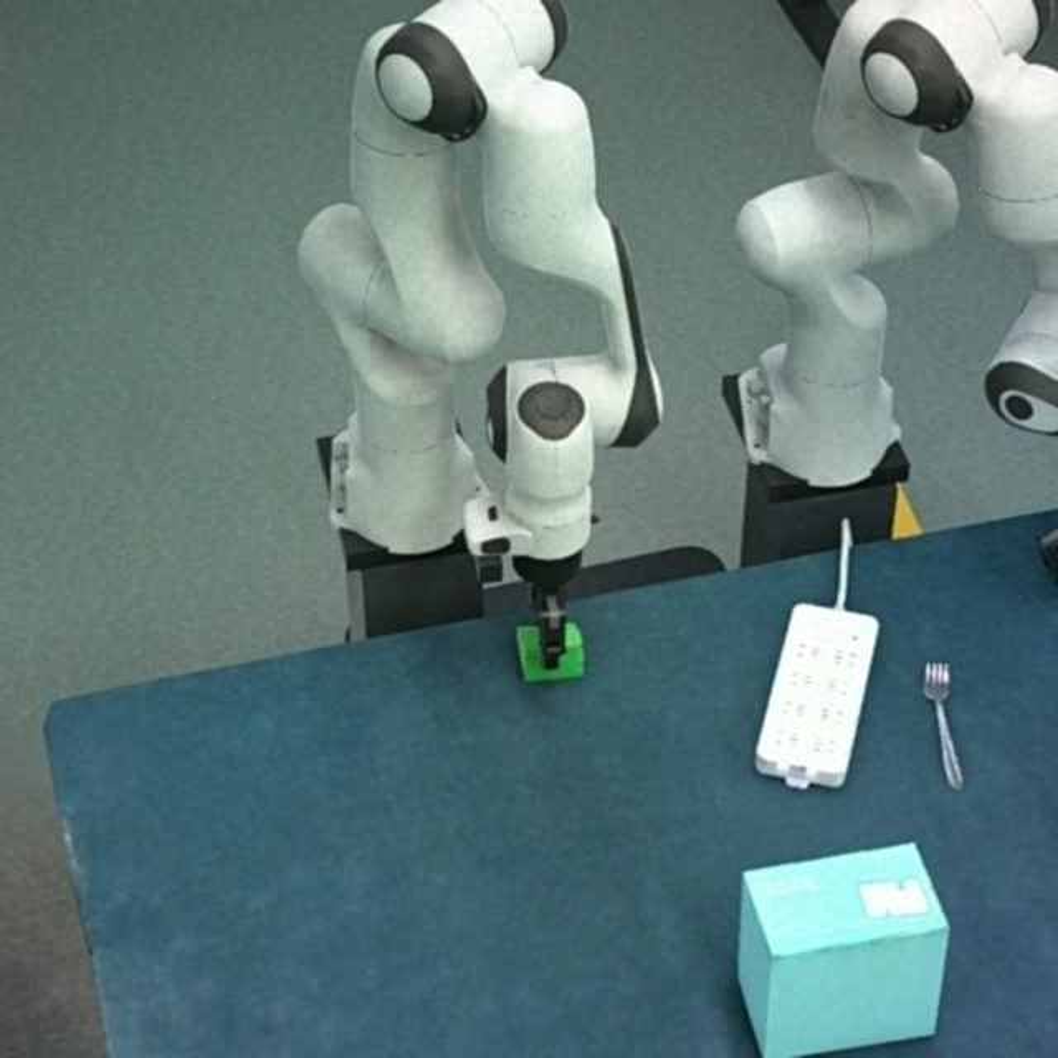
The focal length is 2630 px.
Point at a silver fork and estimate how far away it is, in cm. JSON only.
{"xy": [954, 771], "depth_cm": 277.1}
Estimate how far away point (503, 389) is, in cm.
271.4
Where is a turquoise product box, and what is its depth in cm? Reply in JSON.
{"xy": [873, 919], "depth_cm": 242.5}
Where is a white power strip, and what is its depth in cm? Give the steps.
Location: (814, 716)
Edge pixels: (773, 685), (860, 707)
Size in pixels = √((860 - 773)² + (707 - 685)²) = 90 px
True size ≈ 9.6 cm
Depth = focal length × true size / size in pixels = 2630 × 9.6 / 90 = 280.5 cm
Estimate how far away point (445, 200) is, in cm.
269.4
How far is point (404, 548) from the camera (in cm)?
298.1
